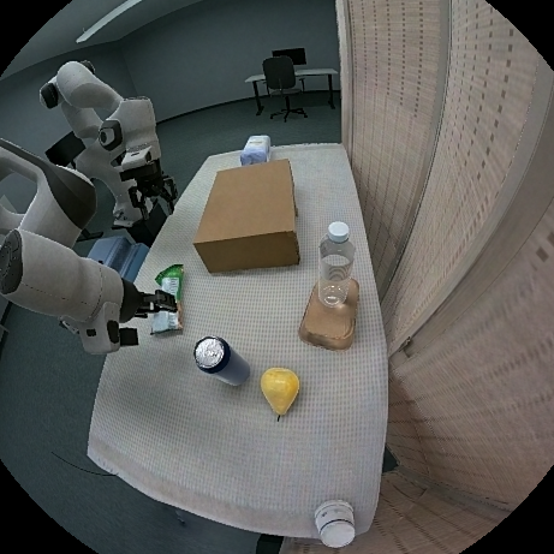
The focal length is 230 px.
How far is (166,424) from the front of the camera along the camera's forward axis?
1.358 feet

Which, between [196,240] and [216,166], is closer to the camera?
[196,240]

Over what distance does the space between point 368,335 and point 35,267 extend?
0.567 m

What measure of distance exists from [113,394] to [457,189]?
0.853m

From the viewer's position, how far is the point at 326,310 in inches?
18.63

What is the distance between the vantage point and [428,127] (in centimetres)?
43.6

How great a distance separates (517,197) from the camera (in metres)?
0.097

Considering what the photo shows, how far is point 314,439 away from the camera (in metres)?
0.372

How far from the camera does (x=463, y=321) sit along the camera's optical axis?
0.204 metres

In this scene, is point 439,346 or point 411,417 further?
point 411,417

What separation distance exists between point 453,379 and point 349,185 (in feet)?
2.358

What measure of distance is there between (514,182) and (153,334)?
0.718m

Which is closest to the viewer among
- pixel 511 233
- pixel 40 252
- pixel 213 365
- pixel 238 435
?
pixel 511 233

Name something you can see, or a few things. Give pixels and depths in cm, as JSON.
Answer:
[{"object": "yellow pear", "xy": [280, 386], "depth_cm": 38.1}, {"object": "cardboard box", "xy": [231, 226], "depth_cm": 55.4}, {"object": "clear water bottle", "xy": [339, 268], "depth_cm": 35.0}, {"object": "blue drink can", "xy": [206, 355], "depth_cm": 34.6}, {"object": "light brown container", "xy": [335, 327], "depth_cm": 44.9}]

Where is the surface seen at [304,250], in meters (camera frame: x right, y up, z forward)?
(0.076, 0.073, 0.636)

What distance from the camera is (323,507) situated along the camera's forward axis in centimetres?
26.7

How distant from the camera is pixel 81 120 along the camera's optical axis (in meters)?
0.474

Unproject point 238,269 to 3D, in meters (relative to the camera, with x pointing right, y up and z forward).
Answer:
(-0.104, 0.019, 0.624)
